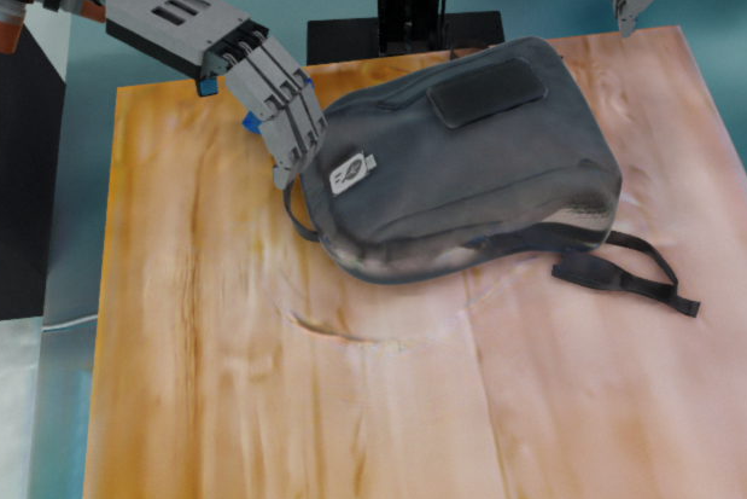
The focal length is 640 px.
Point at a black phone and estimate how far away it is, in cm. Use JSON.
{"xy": [521, 86], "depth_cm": 89.5}
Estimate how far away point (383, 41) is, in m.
1.54
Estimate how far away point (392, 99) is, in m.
0.95
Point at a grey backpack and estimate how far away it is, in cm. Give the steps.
Location: (371, 220)
Endpoints: (490, 260), (513, 38)
Span in pixels = √((513 − 490)² + (260 − 38)²) = 223 px
Real span ≈ 33.6 cm
Distance = focal length × real span / span in pixels = 640 × 33.6 / 223 = 96.4 cm
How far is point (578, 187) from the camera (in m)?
0.86
